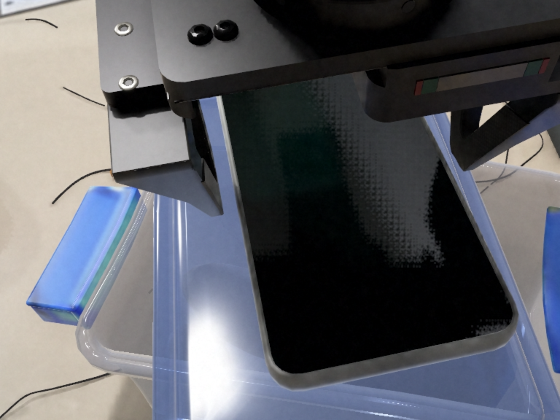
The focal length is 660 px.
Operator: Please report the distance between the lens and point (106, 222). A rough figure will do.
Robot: 29 centimeters
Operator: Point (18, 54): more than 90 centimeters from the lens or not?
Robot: no
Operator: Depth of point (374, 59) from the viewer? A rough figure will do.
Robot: 15 centimeters
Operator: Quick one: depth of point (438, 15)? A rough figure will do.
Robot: 15 centimeters
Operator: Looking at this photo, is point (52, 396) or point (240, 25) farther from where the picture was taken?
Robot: point (52, 396)
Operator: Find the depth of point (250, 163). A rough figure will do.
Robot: 25 centimeters
